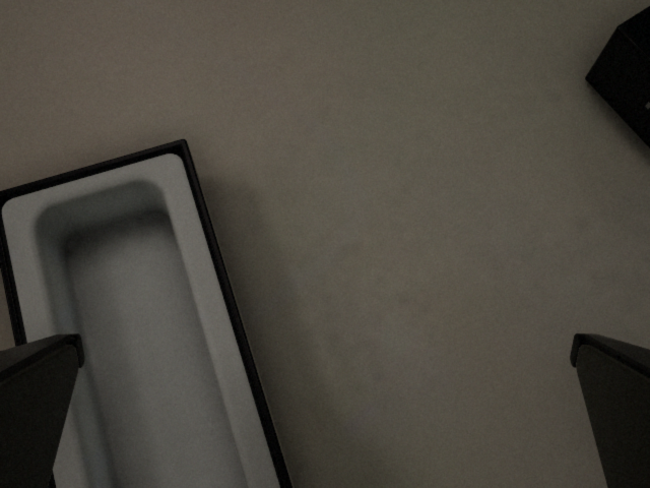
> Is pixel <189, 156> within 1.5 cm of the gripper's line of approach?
no
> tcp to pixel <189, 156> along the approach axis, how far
approximately 6.1 cm
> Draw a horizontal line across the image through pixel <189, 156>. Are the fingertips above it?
no
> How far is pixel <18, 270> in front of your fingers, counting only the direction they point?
approximately 4.0 cm
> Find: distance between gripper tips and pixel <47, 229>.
approximately 8.4 cm
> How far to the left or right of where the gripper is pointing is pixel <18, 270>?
left 6.7 cm
